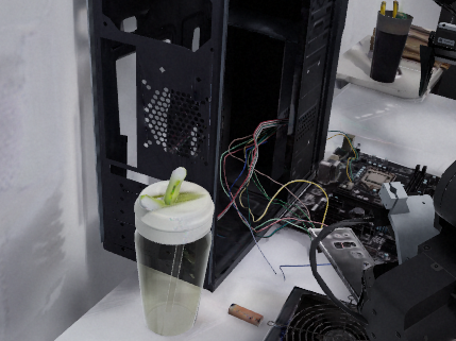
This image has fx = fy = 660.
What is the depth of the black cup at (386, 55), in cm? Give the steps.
Real size ≈ 15.7 cm
Edge pixels: (381, 81), (394, 18)
Size in pixels = √((394 − 381)² + (81 − 18)²) = 64 px
Distance = focal length × real size ÷ size in pixels = 660 × 15.7 ÷ 64 = 161.9 cm
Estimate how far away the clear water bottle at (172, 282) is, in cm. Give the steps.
Real size ≈ 7.5 cm
Edge pixels: (139, 282), (203, 283)
Size in pixels = √((203 − 139)² + (283 − 282)²) = 64 px
Distance = focal length × real size ÷ size in pixels = 660 × 7.5 ÷ 64 = 77.3 cm
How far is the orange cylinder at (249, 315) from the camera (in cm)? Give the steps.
Real size ≈ 4.6 cm
Edge pixels: (229, 307), (262, 321)
Size in pixels = √((262 − 229)² + (321 − 307)²) = 36 px
Distance = focal length × real size ÷ size in pixels = 660 × 4.6 ÷ 36 = 84.3 cm
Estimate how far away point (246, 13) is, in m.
1.060
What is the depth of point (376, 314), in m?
0.484
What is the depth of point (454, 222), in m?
0.485
